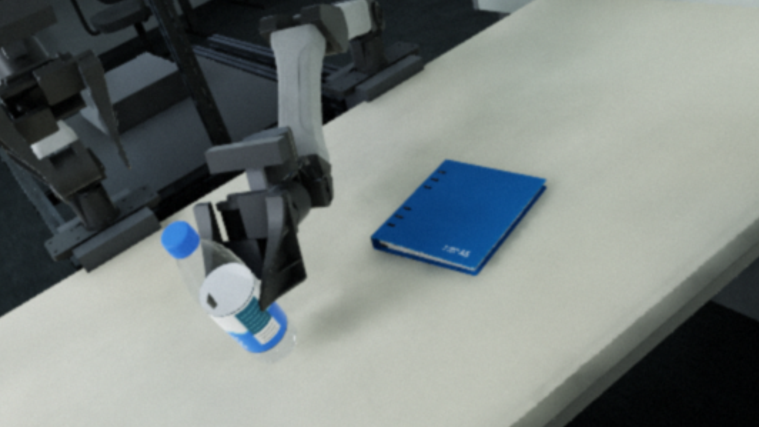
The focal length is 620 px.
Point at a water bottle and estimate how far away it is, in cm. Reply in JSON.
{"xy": [236, 287], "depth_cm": 60.1}
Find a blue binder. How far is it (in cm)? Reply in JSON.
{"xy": [482, 210], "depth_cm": 79.8}
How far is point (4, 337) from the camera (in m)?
0.932
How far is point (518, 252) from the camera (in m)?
0.744
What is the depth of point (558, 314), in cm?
65.5
